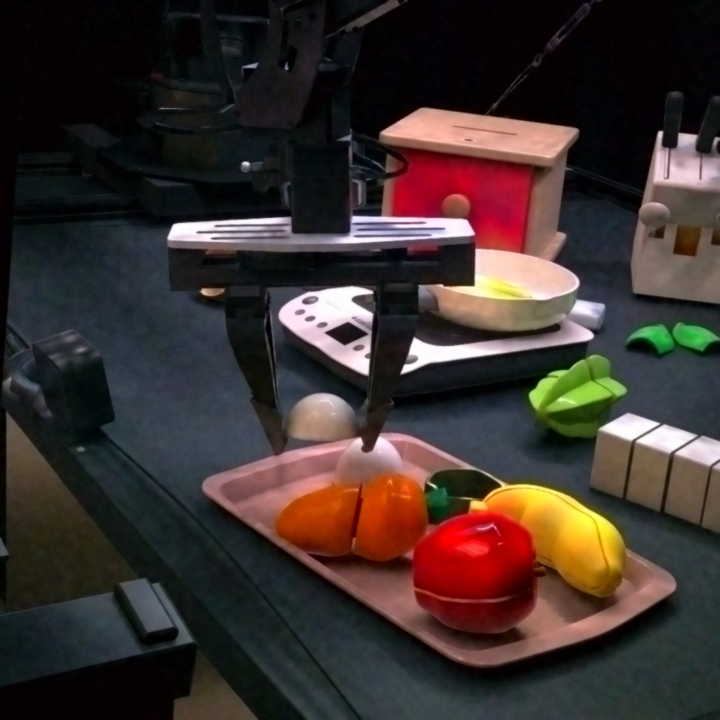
> Find the distance between the red toy fruit at x=439, y=564 and the green toy food at x=574, y=394. Answer in inches.
Approx. 10 inches.
> Can you tell how far the spot at x=635, y=149 is from the camera (inches)?
Approx. 59 inches.
> What distance separates the yellow banana at x=555, y=534 from the white domed toy at x=307, y=423 (inches)?
Approx. 5 inches.
> I want to know how far the red toy fruit at x=439, y=564 is from the camera. Answer in inches.
Approx. 25 inches.
> Give me the range from the camera to the green toy food at x=574, y=394. Answer in inches.
Approx. 34 inches.
